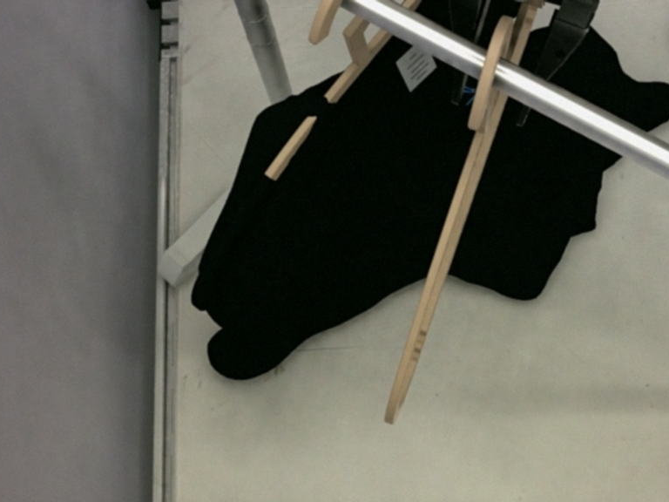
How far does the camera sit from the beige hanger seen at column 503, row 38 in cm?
53.4
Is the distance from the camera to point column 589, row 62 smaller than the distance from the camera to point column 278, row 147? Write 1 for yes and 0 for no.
0
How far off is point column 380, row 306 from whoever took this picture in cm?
93.7
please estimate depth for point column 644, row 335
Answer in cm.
90.1
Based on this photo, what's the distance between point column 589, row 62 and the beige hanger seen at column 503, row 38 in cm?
39.8
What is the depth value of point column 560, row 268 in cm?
92.7
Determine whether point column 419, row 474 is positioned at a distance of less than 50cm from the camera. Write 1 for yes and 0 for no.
0
